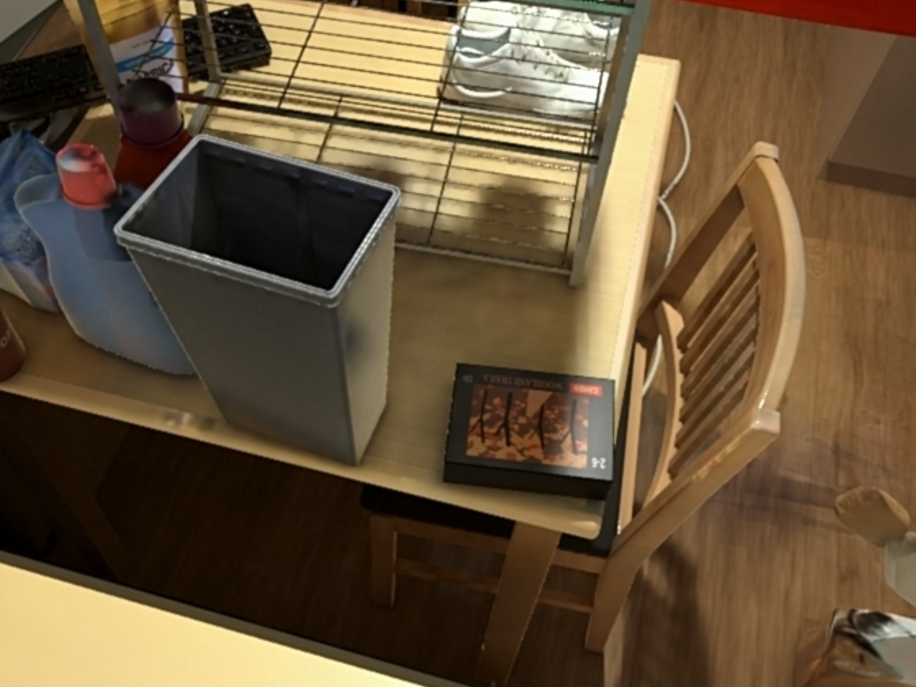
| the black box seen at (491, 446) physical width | 195 mm |
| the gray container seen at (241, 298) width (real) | 273 mm |
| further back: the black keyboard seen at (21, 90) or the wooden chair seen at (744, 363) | the black keyboard |
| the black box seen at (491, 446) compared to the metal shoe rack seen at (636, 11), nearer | the metal shoe rack |
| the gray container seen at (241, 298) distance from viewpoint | 849 mm |
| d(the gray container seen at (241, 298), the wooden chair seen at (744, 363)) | 678 mm |
